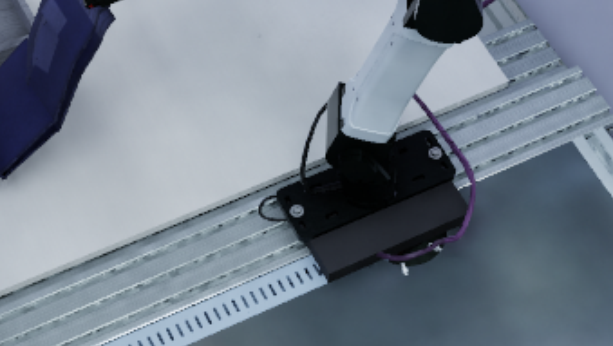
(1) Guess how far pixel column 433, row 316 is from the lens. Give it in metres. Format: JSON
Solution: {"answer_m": 1.71}
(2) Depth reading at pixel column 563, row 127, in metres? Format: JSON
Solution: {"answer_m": 1.85}
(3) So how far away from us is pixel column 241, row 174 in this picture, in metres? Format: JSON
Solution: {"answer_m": 1.80}
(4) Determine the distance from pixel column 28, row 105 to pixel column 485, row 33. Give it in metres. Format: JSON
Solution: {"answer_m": 0.58}
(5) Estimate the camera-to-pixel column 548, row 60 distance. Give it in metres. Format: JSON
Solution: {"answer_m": 1.91}
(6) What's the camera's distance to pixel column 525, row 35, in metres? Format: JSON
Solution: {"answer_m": 1.93}
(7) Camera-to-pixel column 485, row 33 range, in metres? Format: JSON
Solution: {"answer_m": 1.96}
